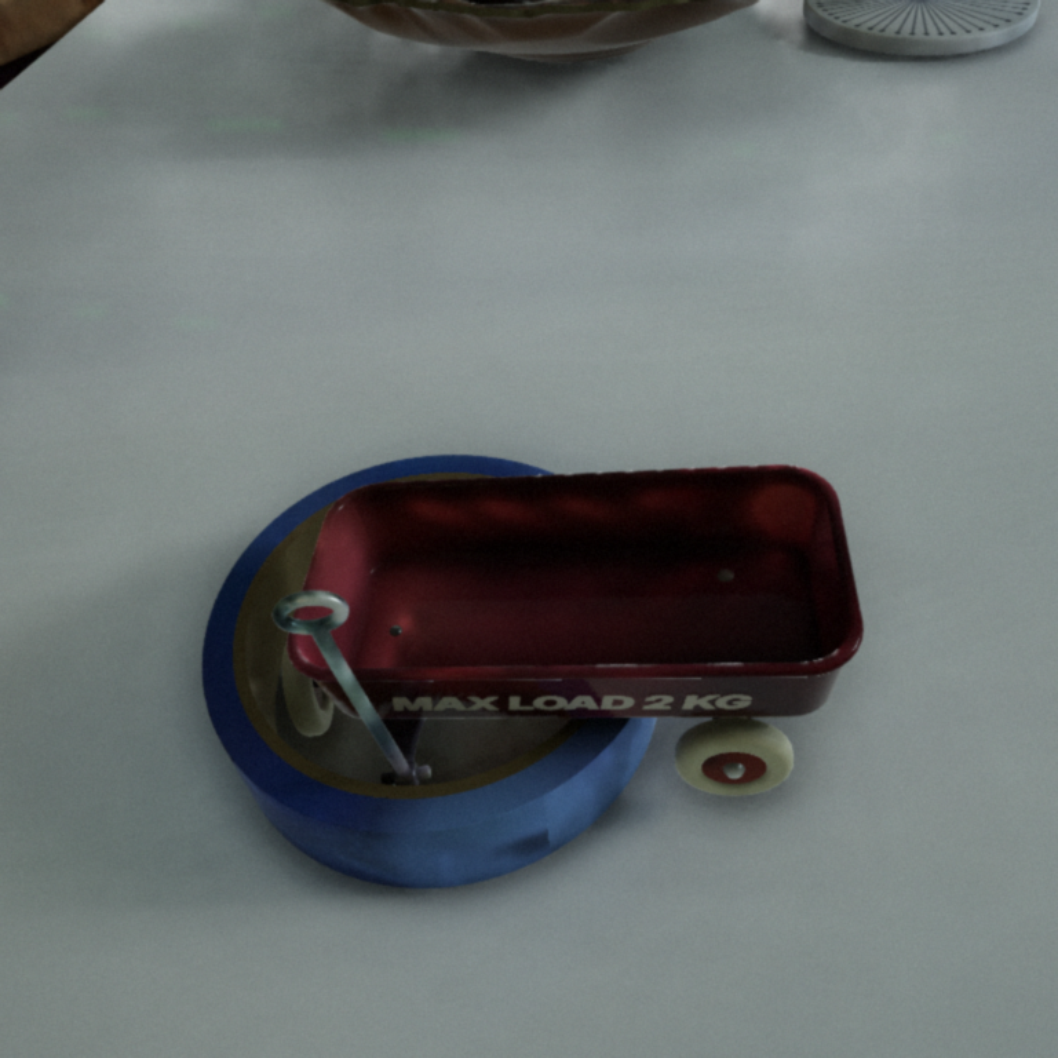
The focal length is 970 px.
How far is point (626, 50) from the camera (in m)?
0.434
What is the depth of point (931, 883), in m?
0.179
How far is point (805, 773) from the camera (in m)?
0.196
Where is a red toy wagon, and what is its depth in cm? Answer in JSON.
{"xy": [474, 628], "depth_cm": 19.4}
